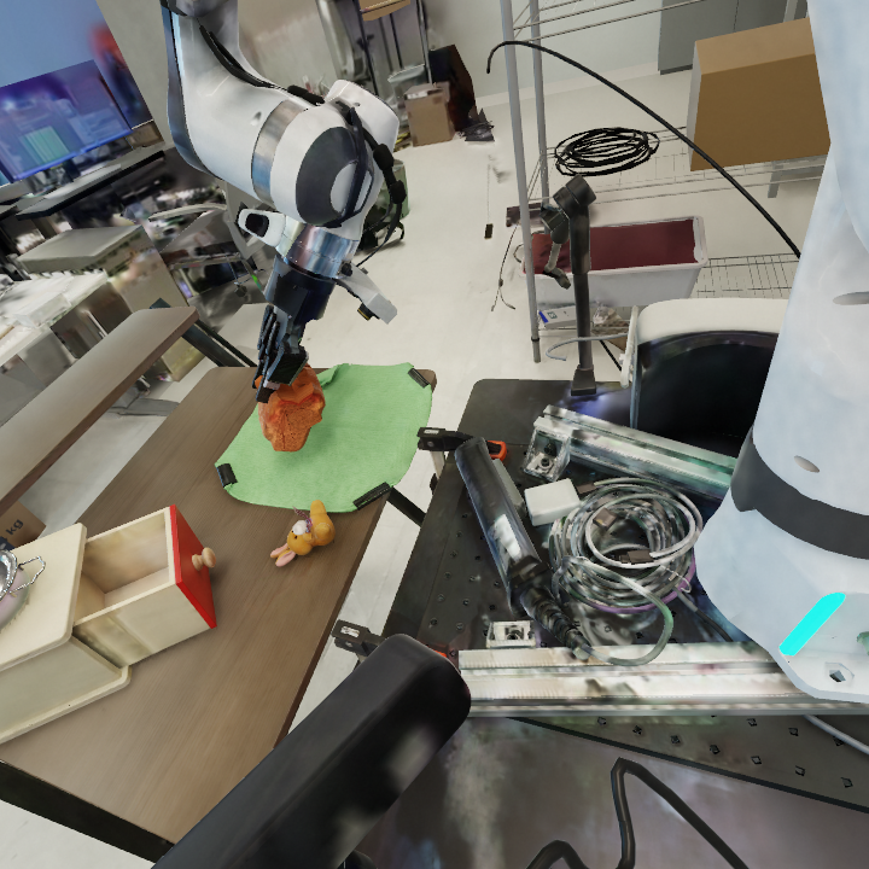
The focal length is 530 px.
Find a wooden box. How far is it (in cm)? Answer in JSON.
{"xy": [80, 651], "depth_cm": 50.4}
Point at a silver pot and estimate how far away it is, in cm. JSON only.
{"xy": [7, 608], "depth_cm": 49.6}
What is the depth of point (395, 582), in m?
1.386
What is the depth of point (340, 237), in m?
0.562
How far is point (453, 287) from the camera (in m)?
2.411
